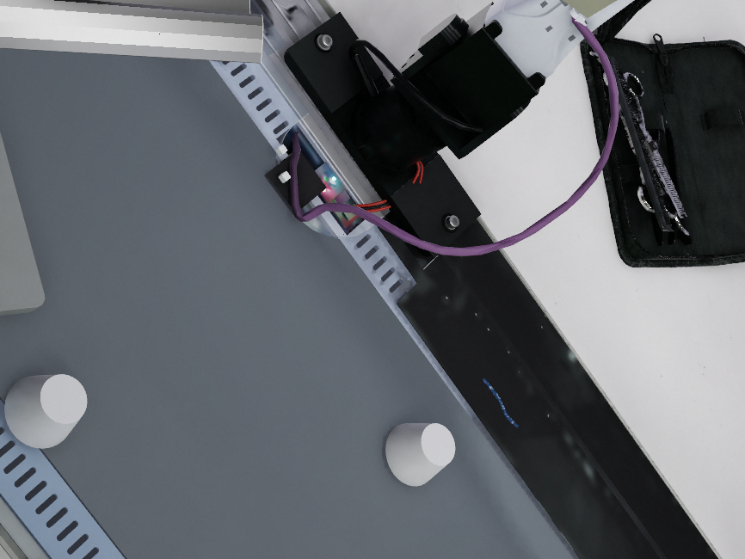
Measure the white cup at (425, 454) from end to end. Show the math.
True span ≈ 5.0 cm
Opposite edges: (386, 454), (454, 454)
Span in the image = 454 − 386 = 68 px
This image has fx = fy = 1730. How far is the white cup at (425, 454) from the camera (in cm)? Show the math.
Depth = focal length × true span / span in the image = 1730 × 5.0 / 68 = 127.2 cm
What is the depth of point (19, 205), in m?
1.128
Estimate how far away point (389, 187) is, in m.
1.360
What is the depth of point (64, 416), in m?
1.085
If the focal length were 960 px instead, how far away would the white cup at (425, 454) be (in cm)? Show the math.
Depth = focal length × true span / span in the image = 960 × 5.0 / 68 = 70.6 cm
